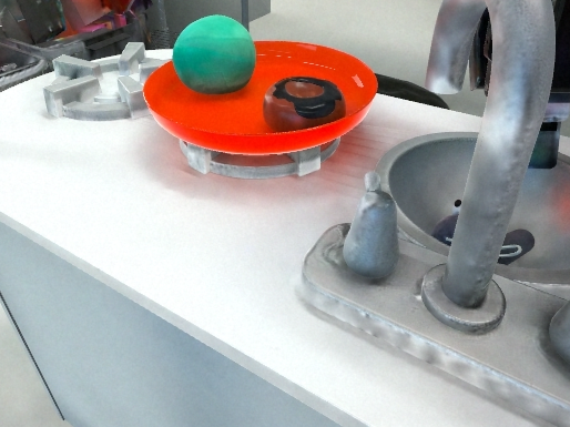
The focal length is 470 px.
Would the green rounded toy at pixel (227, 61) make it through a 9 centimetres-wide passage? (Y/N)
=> Y
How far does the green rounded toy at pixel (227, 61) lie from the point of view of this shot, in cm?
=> The depth is 36.0 centimetres.
